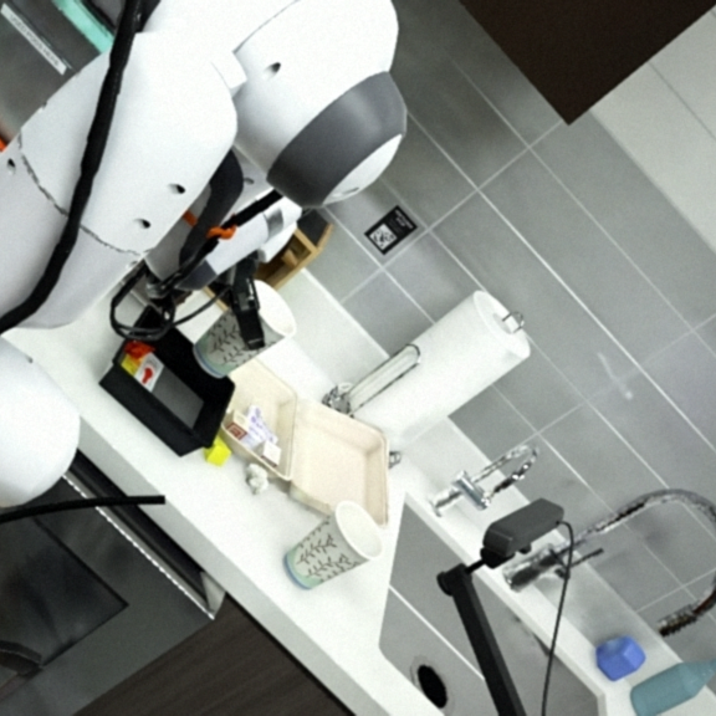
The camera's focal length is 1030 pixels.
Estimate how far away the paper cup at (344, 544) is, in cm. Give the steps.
Real span ≈ 13.4 cm
Edge pixels: (298, 588), (371, 519)
Span in pixels = √((371 - 298)² + (588 - 519)²) = 100 px
Distance = focal length · real span / span in pixels = 1030 · 13.4 / 100 = 138.0 cm
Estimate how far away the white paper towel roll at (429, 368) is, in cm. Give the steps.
Real span ≈ 13.3 cm
Edge pixels: (409, 344), (460, 406)
Span in pixels = √((460 - 409)² + (406 - 344)²) = 80 px
Distance = focal length · real span / span in pixels = 1030 · 13.3 / 80 = 171.2 cm
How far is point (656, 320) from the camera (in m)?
1.675
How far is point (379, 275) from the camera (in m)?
1.754
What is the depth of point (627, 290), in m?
1.666
